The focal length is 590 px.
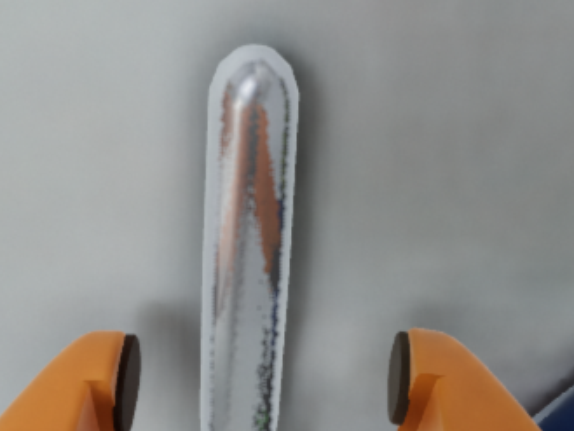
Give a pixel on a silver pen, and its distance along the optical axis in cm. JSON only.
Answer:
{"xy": [241, 264], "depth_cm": 5.9}

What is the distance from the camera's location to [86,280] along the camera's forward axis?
0.072 meters

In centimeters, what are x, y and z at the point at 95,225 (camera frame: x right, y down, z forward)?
(-2.2, 0.1, 6.7)

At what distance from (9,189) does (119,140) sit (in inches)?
0.56

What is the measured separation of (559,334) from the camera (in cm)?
8.5

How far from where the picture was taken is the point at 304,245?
0.071m

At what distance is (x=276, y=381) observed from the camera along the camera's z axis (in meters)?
0.074

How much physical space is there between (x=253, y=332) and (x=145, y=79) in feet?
0.095

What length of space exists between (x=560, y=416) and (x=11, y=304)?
7.6cm

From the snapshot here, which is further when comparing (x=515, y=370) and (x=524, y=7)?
(x=515, y=370)

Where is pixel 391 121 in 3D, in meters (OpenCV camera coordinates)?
(0.011, -0.010, 0.061)

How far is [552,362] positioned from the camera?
89 millimetres

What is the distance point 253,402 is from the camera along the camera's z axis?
0.238 feet

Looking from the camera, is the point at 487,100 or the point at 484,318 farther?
the point at 484,318

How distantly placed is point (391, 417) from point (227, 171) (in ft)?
0.108

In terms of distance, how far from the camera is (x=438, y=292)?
78 mm

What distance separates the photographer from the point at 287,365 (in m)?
0.086
